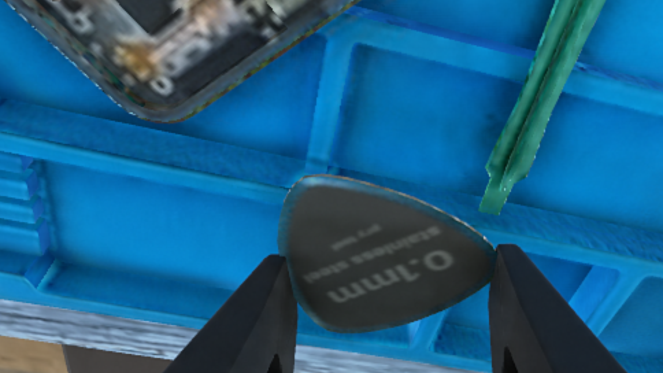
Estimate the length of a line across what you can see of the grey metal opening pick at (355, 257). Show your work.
True size ≈ 3.3 cm
Endpoints: (276, 239), (483, 287)
Size in the image = √((483 - 276)² + (287 - 239)²) = 212 px
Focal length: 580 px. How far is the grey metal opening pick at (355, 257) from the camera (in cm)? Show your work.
Depth = focal length × true size / size in the image = 580 × 3.3 / 212 = 9.0 cm
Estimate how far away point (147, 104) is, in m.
0.10
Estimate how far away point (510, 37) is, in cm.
10.6
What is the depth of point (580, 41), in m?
0.10
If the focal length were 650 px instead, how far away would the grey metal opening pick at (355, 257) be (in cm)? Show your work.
Depth = focal length × true size / size in the image = 650 × 3.3 / 212 = 10.1 cm
